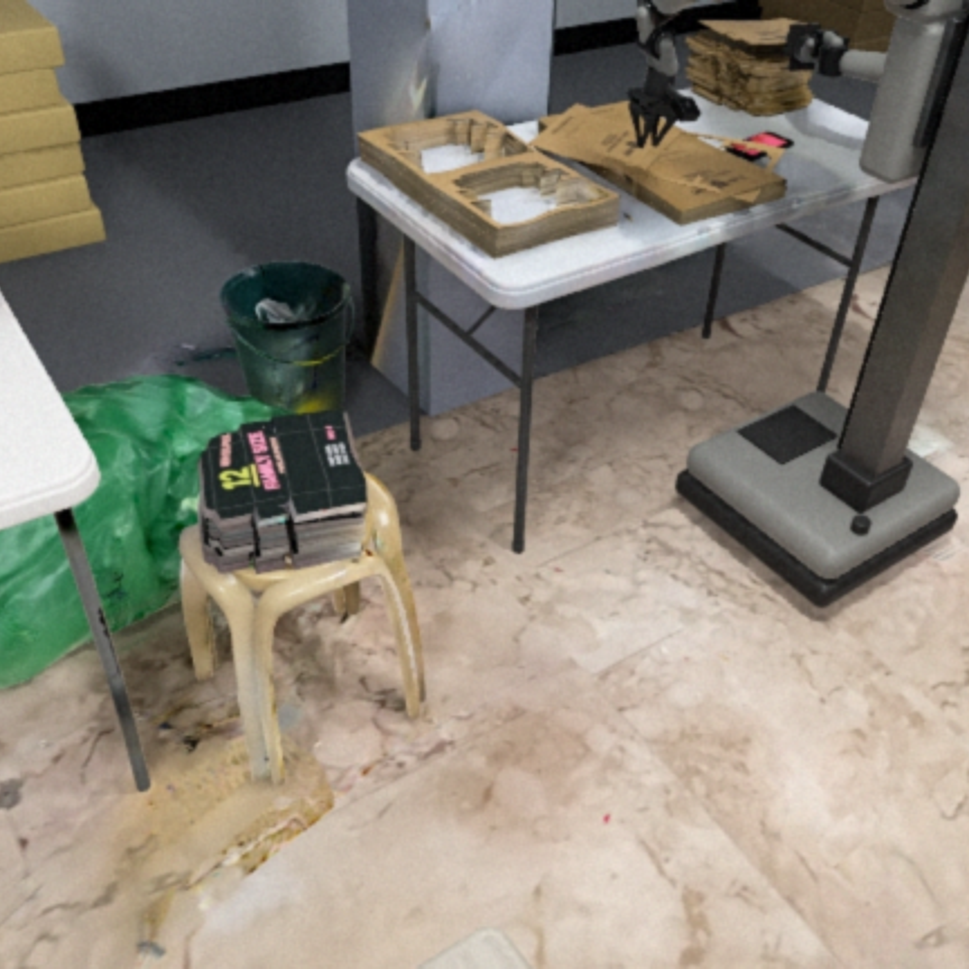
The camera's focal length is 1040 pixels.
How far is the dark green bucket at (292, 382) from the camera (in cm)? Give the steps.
Real size ≈ 28.0 cm
Edge pixels: (233, 336), (349, 336)
Size in the image = 349 - 233 = 116 px
Depth = focal length × real size / size in the image = 1040 × 28.0 / 116 = 251.0 cm
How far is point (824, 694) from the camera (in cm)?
213.3
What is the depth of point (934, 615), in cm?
233.0
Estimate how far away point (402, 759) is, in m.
1.935
